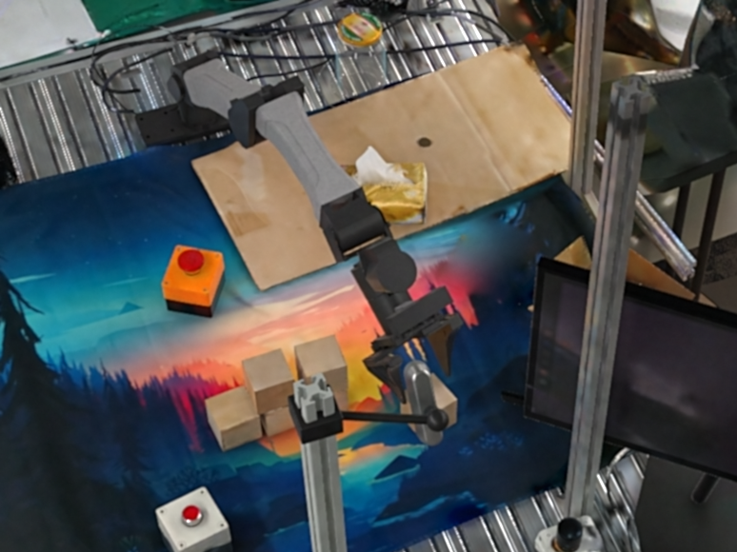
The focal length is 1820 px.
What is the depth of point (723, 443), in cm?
233.9
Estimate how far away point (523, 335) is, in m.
2.728
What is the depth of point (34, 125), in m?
2.940
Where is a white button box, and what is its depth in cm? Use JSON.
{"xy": [204, 549], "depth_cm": 244.1}
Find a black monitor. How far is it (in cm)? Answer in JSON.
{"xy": [688, 375], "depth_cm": 225.0}
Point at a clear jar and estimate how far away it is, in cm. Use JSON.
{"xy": [367, 76], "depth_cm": 294.2}
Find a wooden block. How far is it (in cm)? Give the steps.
Location: (242, 417)
Edge pixels: (223, 393), (243, 443)
Span in pixels = sqrt((243 - 223)**2 + (443 - 393)**2) = 54 px
Physical span ~ 7.8 cm
Distance = focal length * physical span / span in pixels = 1820 * 7.8 / 54 = 262.9 cm
